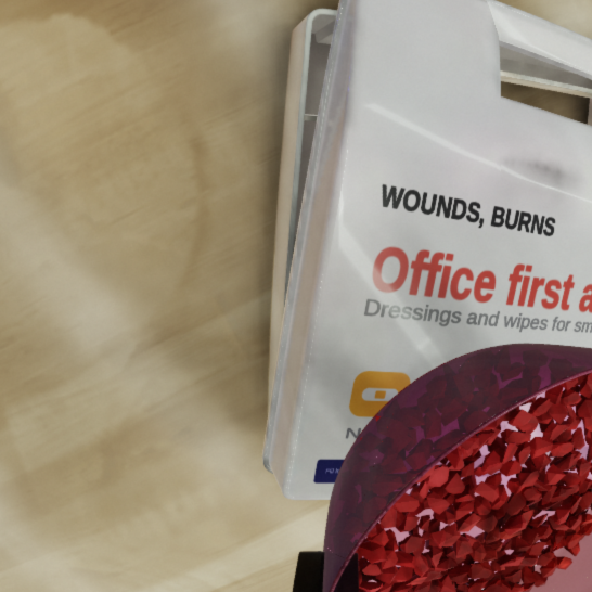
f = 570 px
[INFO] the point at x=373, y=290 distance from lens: 18.8 cm
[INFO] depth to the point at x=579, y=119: 26.6 cm
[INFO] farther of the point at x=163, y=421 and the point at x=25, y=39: The point at x=163, y=421
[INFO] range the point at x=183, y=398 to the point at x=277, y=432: 7.3 cm
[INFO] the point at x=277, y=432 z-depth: 21.4 cm
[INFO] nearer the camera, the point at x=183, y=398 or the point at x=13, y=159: The point at x=13, y=159
